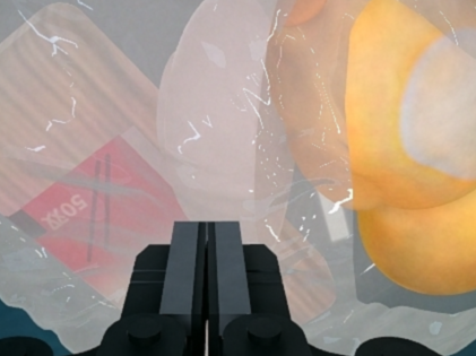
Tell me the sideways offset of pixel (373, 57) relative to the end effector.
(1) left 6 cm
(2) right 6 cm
2
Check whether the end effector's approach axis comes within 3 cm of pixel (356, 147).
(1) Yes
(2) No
2
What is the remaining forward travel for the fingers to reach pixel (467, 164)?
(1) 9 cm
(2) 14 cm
2
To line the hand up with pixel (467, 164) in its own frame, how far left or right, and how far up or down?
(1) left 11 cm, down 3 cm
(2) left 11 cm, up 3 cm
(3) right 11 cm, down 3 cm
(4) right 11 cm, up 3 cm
3
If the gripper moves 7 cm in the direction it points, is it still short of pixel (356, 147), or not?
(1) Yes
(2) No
1
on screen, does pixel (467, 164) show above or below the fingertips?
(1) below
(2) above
2
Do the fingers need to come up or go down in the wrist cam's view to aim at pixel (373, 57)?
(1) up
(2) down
1
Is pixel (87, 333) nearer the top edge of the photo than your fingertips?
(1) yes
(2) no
2
